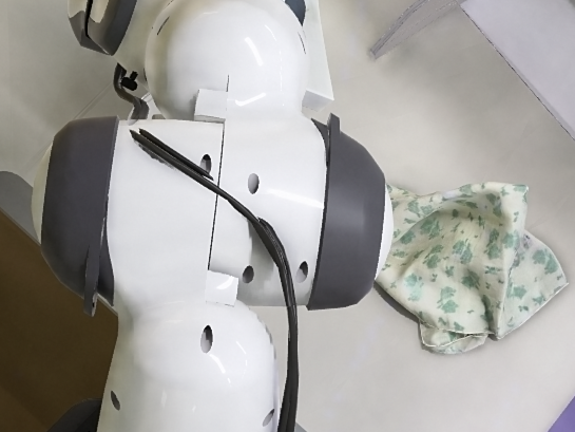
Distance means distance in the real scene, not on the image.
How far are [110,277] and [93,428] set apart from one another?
2.122 ft

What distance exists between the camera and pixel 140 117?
4.085 ft

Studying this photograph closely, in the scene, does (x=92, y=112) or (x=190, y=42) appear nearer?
(x=190, y=42)

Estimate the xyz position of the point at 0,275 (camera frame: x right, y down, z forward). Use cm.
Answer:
(-39.5, 8.1, 262.4)

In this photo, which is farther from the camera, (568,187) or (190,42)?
(568,187)

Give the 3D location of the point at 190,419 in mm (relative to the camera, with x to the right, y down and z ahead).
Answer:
(-55, 116, 1088)

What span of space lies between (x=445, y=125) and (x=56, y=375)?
2.923 ft

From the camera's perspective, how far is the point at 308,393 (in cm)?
176.6

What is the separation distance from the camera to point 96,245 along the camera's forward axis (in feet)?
3.651

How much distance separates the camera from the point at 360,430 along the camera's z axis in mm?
1748

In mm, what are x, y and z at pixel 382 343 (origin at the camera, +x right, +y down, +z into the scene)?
(89, 119, 1779)

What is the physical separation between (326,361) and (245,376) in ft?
2.263

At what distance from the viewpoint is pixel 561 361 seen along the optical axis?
1.758 m

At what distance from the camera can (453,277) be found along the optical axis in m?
1.763

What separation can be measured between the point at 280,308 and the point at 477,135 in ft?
0.851

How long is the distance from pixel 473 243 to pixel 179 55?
0.634m

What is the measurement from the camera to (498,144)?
1.850 meters

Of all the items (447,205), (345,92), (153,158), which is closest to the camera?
(153,158)

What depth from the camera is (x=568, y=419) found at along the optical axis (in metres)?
1.733

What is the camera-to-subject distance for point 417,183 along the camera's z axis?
6.038 ft

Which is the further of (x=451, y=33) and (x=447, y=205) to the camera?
(x=451, y=33)

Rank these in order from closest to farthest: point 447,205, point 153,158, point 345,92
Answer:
point 153,158 → point 447,205 → point 345,92

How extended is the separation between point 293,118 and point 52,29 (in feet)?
2.689
